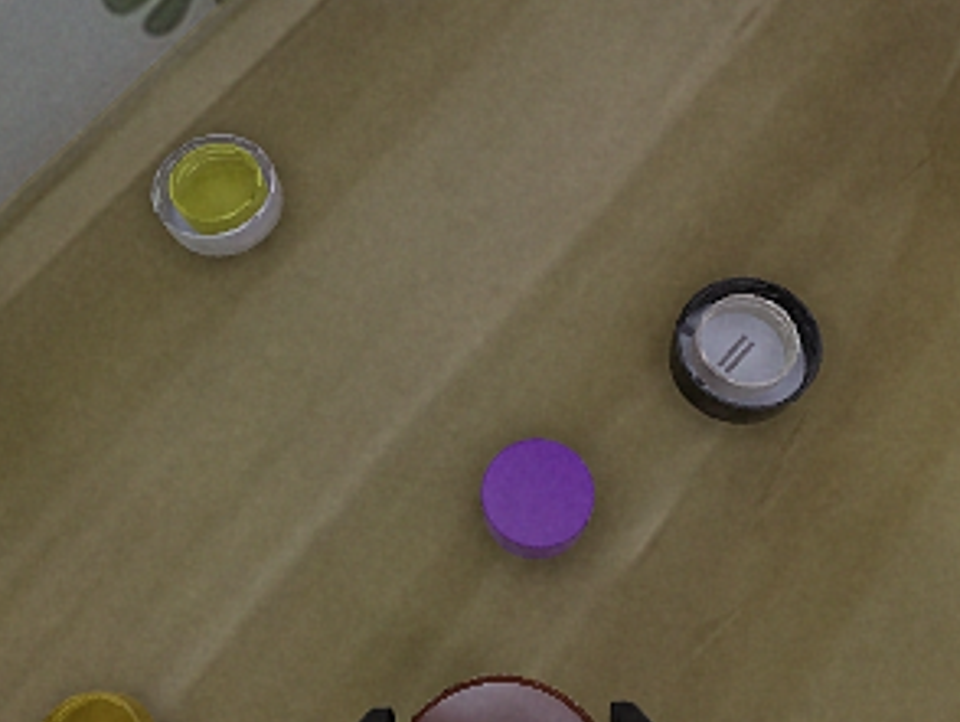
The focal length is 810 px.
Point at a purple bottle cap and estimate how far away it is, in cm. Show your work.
Pixel: (524, 481)
Edges: (537, 438), (537, 557)
Size in the image = 557 - 438 = 119 px
Actual size ≈ 3.3 cm
Distance from the camera = focal length * actual size / size in the image = 810 * 3.3 / 119 = 22.5 cm
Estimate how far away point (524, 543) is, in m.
0.218
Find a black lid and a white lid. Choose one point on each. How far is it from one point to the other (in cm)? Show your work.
Black lid: at (726, 289), depth ≈ 25.0 cm
White lid: at (223, 246), depth ≈ 26.1 cm
Offset in the image plane ≈ 16.0 cm
Depth offset = 26.1 - 25.0 = 1.1 cm
Straight-line distance = sqrt(offset in the image plane^2 + depth offset^2) = sqrt(16.0^2 + 1.1^2) = 16.0 cm
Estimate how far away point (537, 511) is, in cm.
22.0
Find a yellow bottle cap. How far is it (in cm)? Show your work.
Pixel: (217, 187)
Edges: (176, 208), (259, 166)
Size in the image = sqrt((259 - 176)^2 + (208 - 166)^2) = 93 px
Actual size ≈ 3.0 cm
Distance from the camera = focal length * actual size / size in the image = 810 * 3.0 / 93 = 26.1 cm
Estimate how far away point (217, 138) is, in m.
0.269
